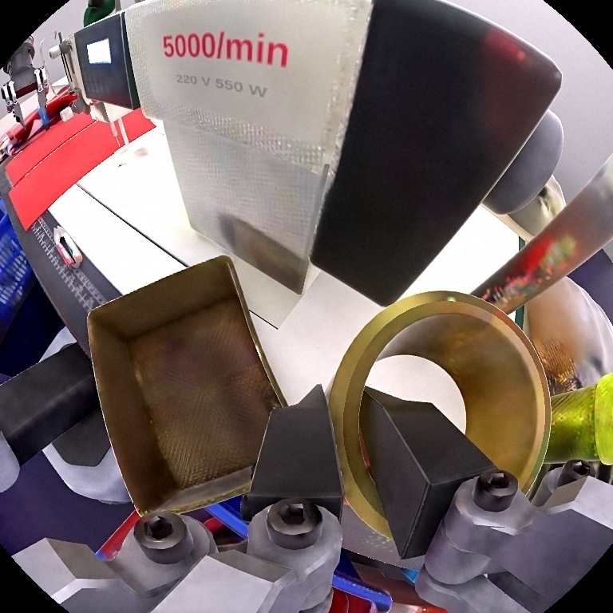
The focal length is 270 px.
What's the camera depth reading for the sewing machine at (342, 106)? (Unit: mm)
around 87 millimeters
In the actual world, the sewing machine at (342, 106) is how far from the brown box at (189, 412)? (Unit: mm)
around 214 millimeters
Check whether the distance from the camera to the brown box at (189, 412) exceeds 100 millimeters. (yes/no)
yes
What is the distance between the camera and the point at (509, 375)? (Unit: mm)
around 73 millimeters
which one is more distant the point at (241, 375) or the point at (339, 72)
the point at (241, 375)
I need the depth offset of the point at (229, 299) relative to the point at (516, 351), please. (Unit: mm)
around 158 millimeters
